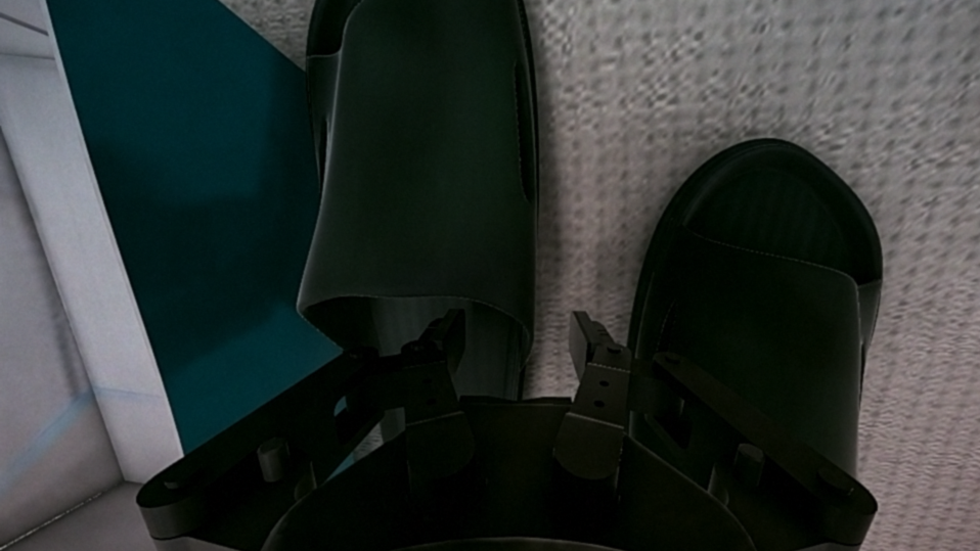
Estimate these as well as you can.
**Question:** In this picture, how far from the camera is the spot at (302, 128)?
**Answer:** 15.7 centimetres

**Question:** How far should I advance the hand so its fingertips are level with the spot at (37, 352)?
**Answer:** 5.2 centimetres

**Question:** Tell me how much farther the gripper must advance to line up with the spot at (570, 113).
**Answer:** 3.5 centimetres

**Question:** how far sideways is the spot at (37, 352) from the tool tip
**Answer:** 32.3 centimetres to the left

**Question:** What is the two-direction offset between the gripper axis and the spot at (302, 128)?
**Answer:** 10.7 centimetres to the left, then 9.6 centimetres up

